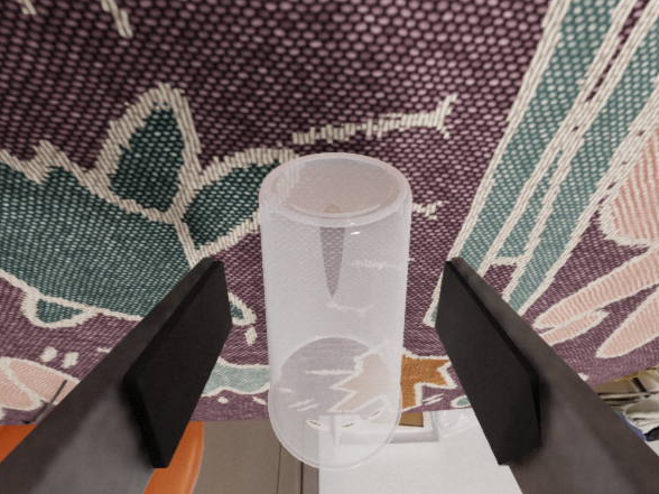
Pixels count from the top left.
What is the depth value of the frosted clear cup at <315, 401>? 130 millimeters
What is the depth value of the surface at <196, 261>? 160 millimeters
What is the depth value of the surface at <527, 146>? 118 millimeters
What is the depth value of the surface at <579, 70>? 98 millimeters
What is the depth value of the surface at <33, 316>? 191 millimeters
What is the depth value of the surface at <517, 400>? 65 millimeters
